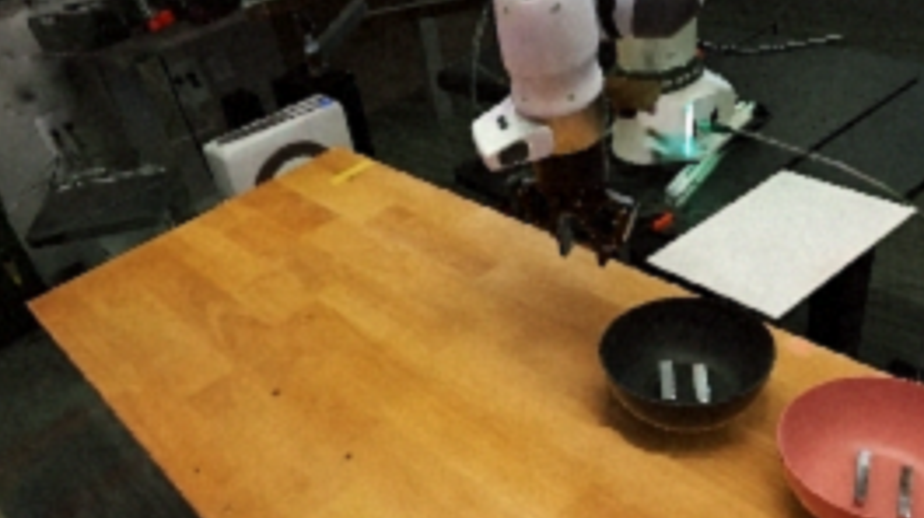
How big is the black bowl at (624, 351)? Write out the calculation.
Real size ≈ 17.0 cm
Edge pixels: (602, 364), (773, 364)
Size in the image = 773 − 602 = 171 px
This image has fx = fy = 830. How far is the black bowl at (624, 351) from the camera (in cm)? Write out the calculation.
Distance from the camera = focal length × real size ÷ size in the image = 830 × 17.0 ÷ 171 = 82.5 cm
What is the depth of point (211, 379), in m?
1.053
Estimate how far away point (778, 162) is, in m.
1.244
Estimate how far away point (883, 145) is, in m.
1.251
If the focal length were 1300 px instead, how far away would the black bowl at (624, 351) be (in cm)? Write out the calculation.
Distance from the camera = focal length × real size ÷ size in the image = 1300 × 17.0 ÷ 171 = 129.2 cm
